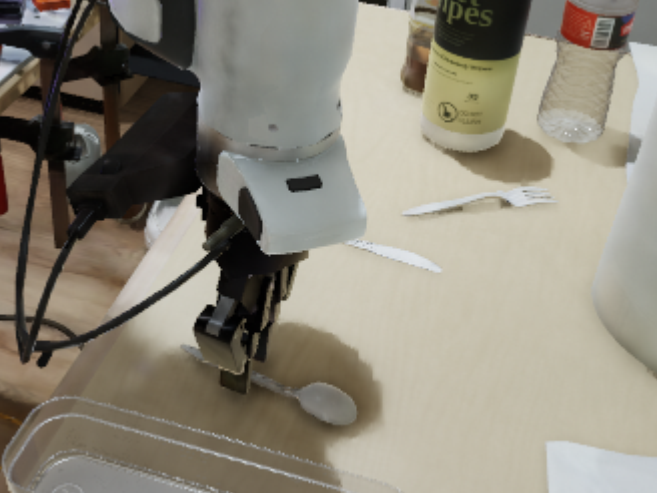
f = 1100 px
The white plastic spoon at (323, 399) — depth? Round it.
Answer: Approx. 79 centimeters.
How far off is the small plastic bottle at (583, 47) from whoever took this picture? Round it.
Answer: Approx. 105 centimeters.
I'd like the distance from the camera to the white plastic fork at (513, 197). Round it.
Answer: Approx. 103 centimeters.
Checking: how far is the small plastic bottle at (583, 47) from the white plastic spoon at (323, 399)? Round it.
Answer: Approx. 47 centimeters.
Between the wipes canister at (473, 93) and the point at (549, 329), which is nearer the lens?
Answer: The point at (549, 329).
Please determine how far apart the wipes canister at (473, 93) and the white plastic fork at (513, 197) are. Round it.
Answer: Approx. 11 centimeters.
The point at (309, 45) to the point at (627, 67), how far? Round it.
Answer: Approx. 76 centimeters.
